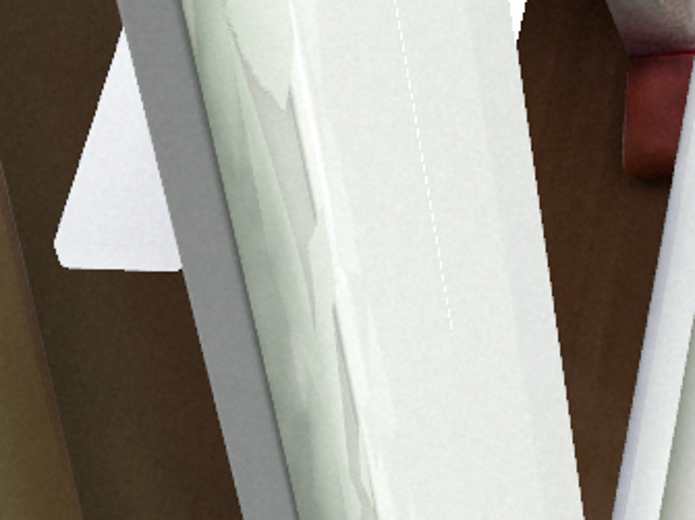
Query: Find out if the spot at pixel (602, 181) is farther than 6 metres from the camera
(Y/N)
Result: N.
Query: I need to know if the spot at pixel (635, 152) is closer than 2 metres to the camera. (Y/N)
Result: N.
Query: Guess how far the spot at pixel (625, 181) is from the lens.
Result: About 3.49 metres.
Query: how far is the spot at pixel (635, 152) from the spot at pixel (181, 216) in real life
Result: About 2.46 metres.
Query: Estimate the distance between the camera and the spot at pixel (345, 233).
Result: About 1.16 metres.
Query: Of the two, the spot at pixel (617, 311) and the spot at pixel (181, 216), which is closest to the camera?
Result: The spot at pixel (181, 216).
